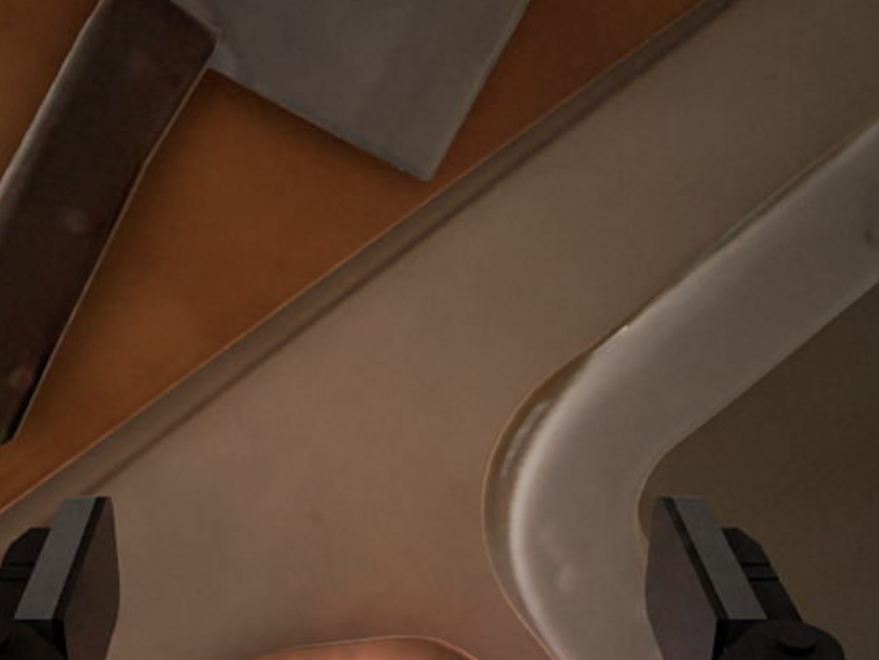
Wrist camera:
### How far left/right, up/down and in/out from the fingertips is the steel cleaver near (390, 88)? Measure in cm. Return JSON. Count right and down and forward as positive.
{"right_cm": 0.6, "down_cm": -3.6, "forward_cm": 18.7}

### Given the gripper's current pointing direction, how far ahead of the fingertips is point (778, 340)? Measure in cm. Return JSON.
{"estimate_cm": 15.4}

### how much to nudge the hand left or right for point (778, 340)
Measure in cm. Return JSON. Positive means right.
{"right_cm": 11.5}

